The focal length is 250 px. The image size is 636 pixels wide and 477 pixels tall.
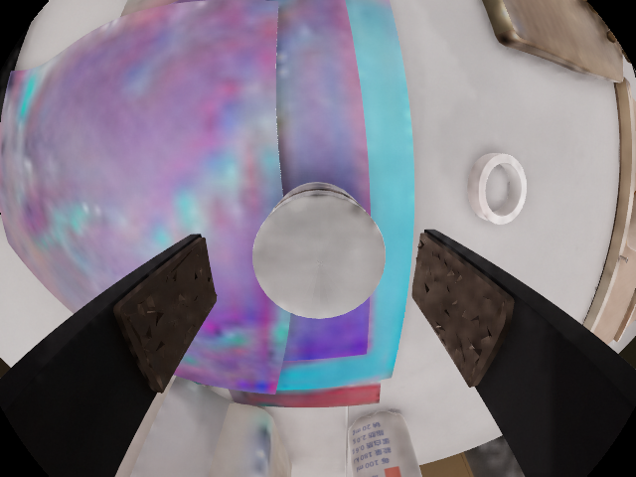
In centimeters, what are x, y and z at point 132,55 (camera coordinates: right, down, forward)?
(-12.2, -12.0, 9.7)

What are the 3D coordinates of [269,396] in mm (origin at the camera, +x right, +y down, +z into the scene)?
(-44, 143, 190)

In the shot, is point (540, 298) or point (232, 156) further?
point (232, 156)

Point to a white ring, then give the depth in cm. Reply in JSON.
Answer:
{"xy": [477, 195], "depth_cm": 12.8}

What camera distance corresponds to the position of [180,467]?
0.11 m

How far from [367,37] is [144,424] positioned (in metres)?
0.33

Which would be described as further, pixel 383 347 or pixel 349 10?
pixel 383 347

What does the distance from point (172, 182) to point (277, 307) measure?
101mm

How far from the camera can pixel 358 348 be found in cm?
16.9

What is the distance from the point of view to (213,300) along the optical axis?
0.08 metres

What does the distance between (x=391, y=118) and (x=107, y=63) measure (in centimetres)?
19.8

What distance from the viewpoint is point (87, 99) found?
103 millimetres

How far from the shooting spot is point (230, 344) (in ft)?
0.53

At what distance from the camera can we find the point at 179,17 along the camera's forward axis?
0.304 ft

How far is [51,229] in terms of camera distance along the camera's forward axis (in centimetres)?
13.2

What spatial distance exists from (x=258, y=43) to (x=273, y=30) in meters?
0.01

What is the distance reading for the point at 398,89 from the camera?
11.9cm
